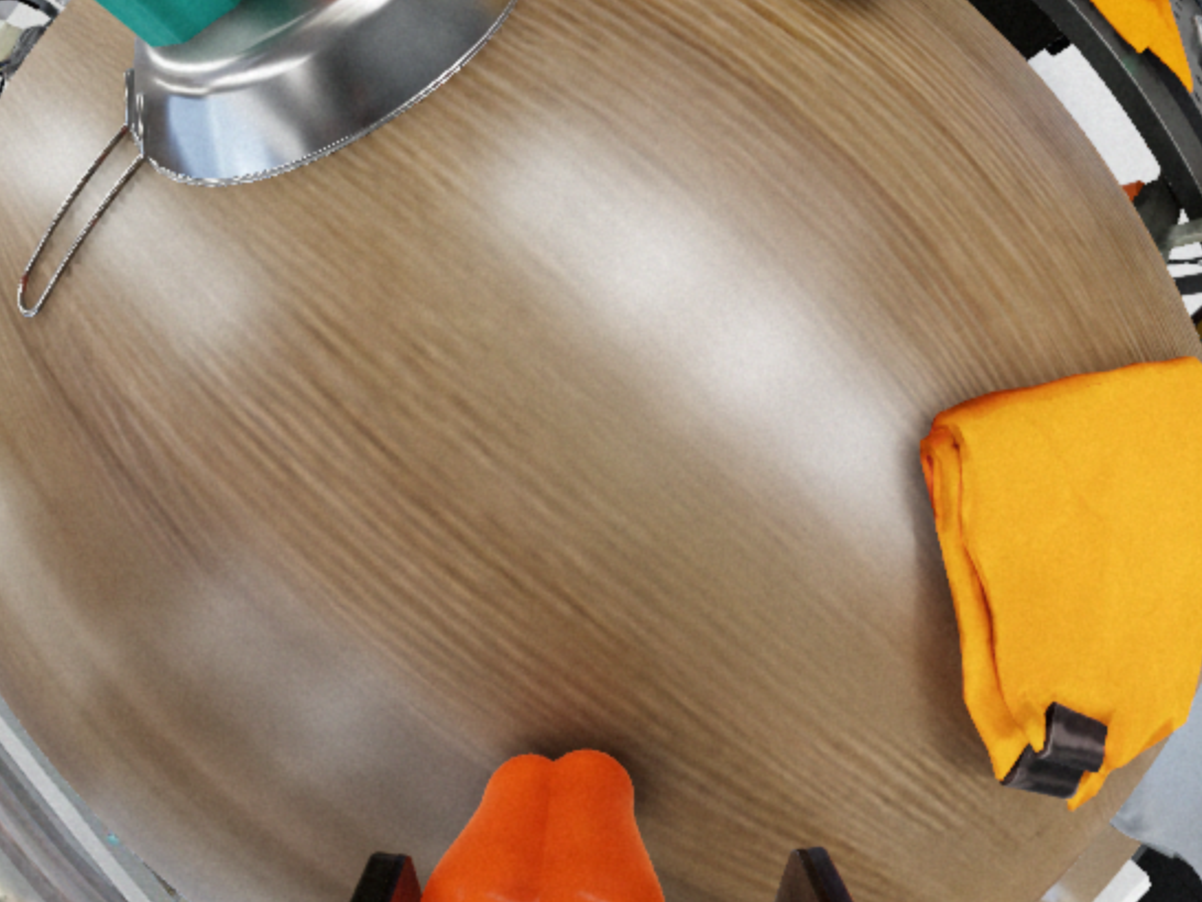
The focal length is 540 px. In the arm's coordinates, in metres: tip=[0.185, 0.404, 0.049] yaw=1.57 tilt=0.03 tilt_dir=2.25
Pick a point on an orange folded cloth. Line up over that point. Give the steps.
Orange folded cloth: pixel (1057, 557)
Where the gripper would land: (595, 765)
Error right in the image ≈ 0.120 m
Error up in the image ≈ 0.053 m
Image right, in the arm's axes = (cos(yaw), sin(yaw)) = (cos(1.57), sin(1.57)) = (0.001, 1.000)
Image up, in the arm's axes = (-sin(yaw), cos(yaw)) = (-1.000, 0.001)
Move = error right × image right + error up × image up = 0.120 × (0.001, 1.000) + 0.053 × (-1.000, 0.001) = (-0.053, 0.120) m
Goal = tip + move = (0.185, 0.404) + (-0.053, 0.120) = (0.132, 0.524) m
Length of the move = √((-0.053)² + 0.120²) = 0.131 m
Already lined up (within 0.02 m)? 0.131 ≥ 0.02, so no
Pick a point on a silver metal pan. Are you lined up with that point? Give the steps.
Silver metal pan: pixel (329, 7)
Where the gripper would land: (595, 765)
Error right in the image ≈ -0.060 m
Error up in the image ≈ 0.182 m
Image right, in the arm's axes = (cos(yaw), sin(yaw)) = (cos(1.57), sin(1.57)) = (0.001, 1.000)
Image up, in the arm's axes = (-sin(yaw), cos(yaw)) = (-1.000, 0.001)
Move = error right × image right + error up × image up = -0.060 × (0.001, 1.000) + 0.182 × (-1.000, 0.001) = (-0.182, -0.060) m
Goal = tip + move = (0.185, 0.404) + (-0.182, -0.060) = (0.003, 0.344) m
Length of the move = √((-0.182)² + (-0.060)²) = 0.192 m
Lined up (within 0.02 m)? 0.192 ≥ 0.02, so no
